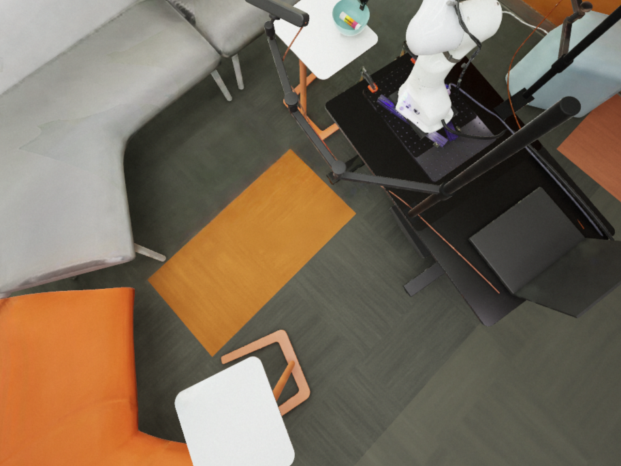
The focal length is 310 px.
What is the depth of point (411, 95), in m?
1.076
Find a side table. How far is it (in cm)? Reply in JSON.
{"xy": [208, 411], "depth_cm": 116.0}
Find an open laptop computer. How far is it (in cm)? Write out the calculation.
Location: (553, 280)
Edges: (528, 194), (608, 294)
Apparent size = sqrt((608 - 528)**2 + (294 - 194)**2) = 128 px
Actual size ~ 40.2 cm
Distance = focal length * actual size / apparent size = 310 * 40.2 / 128 = 97.4 cm
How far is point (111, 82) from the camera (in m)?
1.631
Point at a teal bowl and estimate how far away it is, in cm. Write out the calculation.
Location: (353, 8)
Edges: (332, 17), (368, 17)
Apparent size = 368 - 332 = 36 px
Actual size ~ 16.9 cm
Distance = focal length * actual size / apparent size = 310 * 16.9 / 36 = 145.5 cm
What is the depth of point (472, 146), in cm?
116.6
